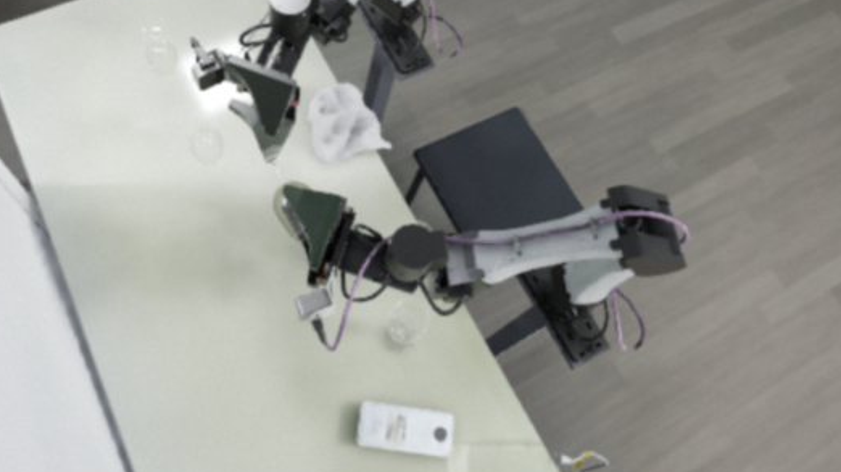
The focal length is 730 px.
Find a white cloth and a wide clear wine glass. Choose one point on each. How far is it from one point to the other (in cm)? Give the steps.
White cloth: pixel (355, 129), depth ≈ 136.1 cm
Wide clear wine glass: pixel (403, 322), depth ≈ 116.4 cm
Gap across the image ≈ 32.8 cm
Depth gap = 136.1 − 116.4 = 19.7 cm
Total distance = √(gap across the image² + depth gap²) = √(32.8² + 19.7²) = 38.3 cm
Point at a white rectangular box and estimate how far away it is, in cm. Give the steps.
Position in the image: (395, 434)
Edge pixels: (359, 422), (452, 435)
Size in the image = √((452 − 359)² + (435 − 422)²) = 94 px
Actual size ≈ 14.8 cm
Depth = focal length × actual size / size in the image = 730 × 14.8 / 94 = 114.9 cm
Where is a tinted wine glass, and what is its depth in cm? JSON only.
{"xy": [277, 200], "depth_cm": 96.7}
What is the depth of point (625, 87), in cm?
238.6
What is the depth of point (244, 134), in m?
1.340
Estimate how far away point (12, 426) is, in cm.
65.8
